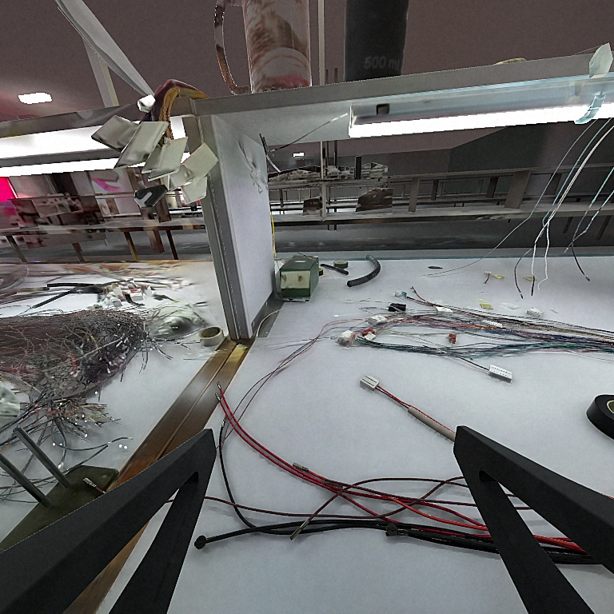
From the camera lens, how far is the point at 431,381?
33.0 centimetres

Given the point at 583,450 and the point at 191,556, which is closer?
the point at 191,556

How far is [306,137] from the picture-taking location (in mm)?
449

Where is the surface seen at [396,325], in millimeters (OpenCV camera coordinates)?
(180, 38, 468)

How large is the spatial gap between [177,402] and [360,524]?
0.256m

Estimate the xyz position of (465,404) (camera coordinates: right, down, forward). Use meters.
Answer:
(0.199, 0.122, 0.294)

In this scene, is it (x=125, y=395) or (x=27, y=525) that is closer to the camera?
(x=27, y=525)

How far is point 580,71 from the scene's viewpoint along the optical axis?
0.798 ft

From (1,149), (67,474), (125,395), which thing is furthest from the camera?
(1,149)

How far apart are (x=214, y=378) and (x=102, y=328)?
0.258 meters

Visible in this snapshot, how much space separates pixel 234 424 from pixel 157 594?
0.757 feet

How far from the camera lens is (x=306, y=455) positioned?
246 mm

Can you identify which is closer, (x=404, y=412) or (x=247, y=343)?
(x=404, y=412)

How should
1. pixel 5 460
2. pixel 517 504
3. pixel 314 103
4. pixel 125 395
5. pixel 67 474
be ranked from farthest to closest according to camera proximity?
pixel 125 395 → pixel 314 103 → pixel 67 474 → pixel 517 504 → pixel 5 460

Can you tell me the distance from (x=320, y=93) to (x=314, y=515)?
434mm

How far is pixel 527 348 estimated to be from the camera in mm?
378

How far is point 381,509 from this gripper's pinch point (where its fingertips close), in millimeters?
166

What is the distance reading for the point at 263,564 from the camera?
174mm

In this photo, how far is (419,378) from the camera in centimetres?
33.6

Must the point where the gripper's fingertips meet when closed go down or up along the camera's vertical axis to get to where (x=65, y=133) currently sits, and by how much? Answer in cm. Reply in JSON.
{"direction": "up", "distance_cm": 31.2}

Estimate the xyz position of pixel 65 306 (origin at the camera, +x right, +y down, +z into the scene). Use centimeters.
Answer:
(-65.6, -0.1, 63.8)

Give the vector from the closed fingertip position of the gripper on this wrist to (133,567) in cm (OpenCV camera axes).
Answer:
(-14.1, 14.1, 7.9)

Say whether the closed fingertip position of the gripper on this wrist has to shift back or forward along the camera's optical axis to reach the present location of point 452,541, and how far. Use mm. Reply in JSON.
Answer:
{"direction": "forward", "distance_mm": 83}

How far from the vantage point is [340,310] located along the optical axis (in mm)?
540

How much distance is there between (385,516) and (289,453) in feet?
0.331

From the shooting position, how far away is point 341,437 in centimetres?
26.1

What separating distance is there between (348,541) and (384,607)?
3.7 centimetres
